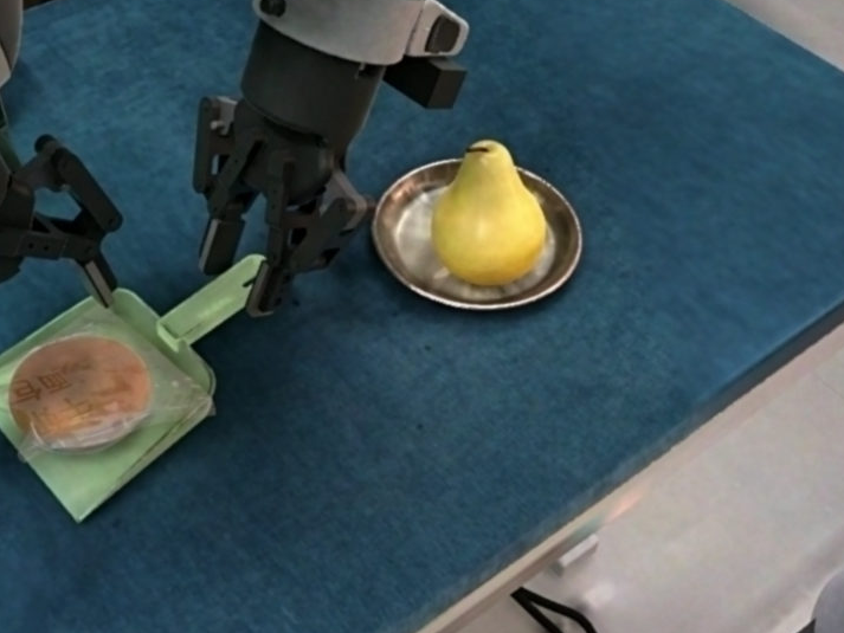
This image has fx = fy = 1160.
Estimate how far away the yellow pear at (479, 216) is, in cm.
72.7
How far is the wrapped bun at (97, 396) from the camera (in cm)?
65.9
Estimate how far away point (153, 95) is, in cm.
88.1
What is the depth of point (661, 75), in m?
0.91
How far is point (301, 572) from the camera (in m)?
0.61
